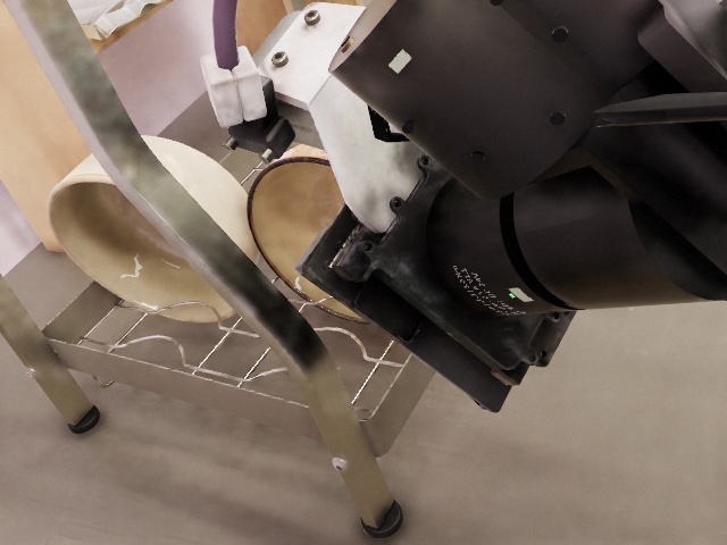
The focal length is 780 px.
The distance between the lens and the silver dish rack located at [342, 432] is 15.3 inches.
Between the point at [535, 189] and the point at [400, 204], the one that comes first in depth is the point at [535, 189].
Between the point at [475, 97] and the point at [88, 184], the one lying at greater depth is the point at [88, 184].
